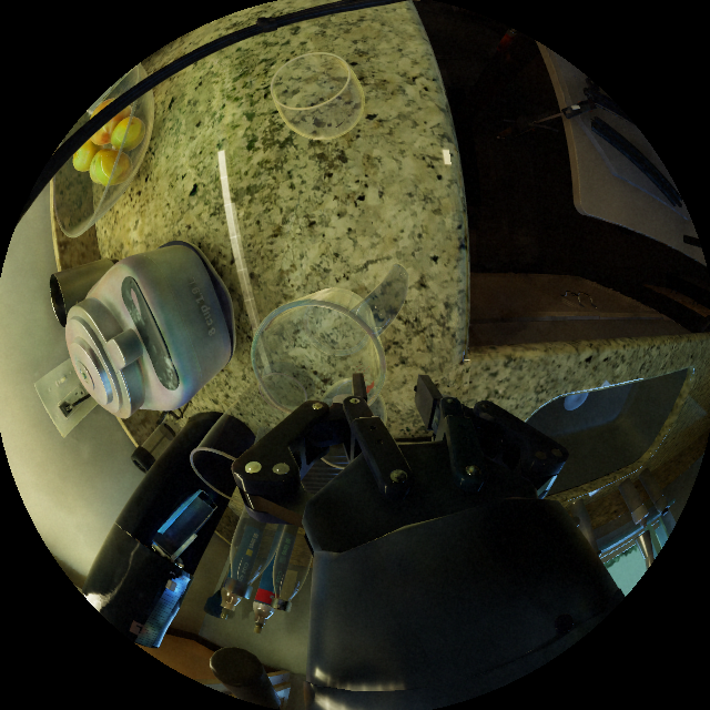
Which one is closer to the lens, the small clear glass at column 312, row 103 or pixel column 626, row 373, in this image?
the small clear glass at column 312, row 103
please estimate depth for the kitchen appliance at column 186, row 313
0.222 metres
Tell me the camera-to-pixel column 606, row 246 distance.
0.831 metres
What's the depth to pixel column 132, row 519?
0.189 metres
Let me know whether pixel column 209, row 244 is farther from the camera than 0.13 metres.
yep
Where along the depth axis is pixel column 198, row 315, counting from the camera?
0.239 metres
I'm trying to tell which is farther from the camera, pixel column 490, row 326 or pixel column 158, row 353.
pixel column 490, row 326
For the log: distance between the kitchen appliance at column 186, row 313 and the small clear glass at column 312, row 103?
0.274 metres
